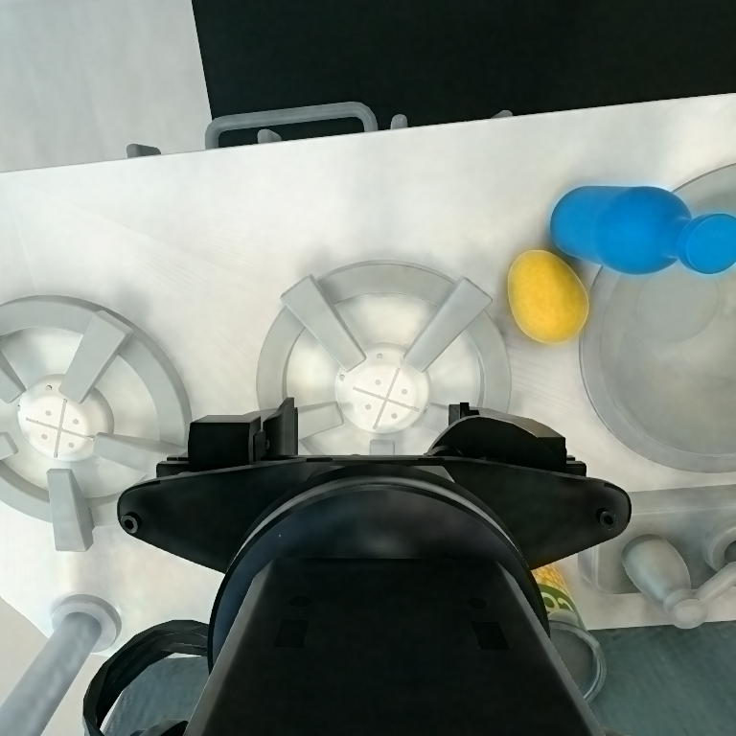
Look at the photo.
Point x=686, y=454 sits eleven inches from the camera.
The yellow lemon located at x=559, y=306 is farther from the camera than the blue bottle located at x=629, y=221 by two inches.
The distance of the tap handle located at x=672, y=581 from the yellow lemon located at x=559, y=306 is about six inches.
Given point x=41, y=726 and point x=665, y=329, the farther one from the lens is point x=665, y=329.
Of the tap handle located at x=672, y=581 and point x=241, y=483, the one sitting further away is the tap handle located at x=672, y=581.
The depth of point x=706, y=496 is eleven inches.
